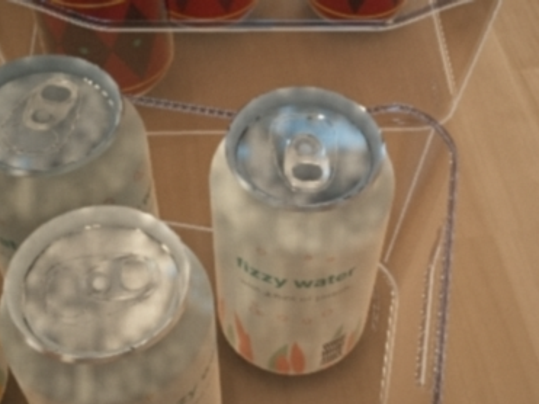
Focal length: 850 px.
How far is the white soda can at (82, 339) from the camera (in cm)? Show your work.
Physical span ≈ 6.3 cm
Endpoints: (1, 346), (214, 330)
Span in the image = sqrt((214 - 1)^2 + (346 - 330)^2) = 214 px
Distance = focal length * physical span / span in the image = 850 * 6.3 / 214 = 25.0 cm
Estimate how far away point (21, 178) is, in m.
0.28
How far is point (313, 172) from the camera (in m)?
0.29
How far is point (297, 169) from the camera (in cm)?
28.6
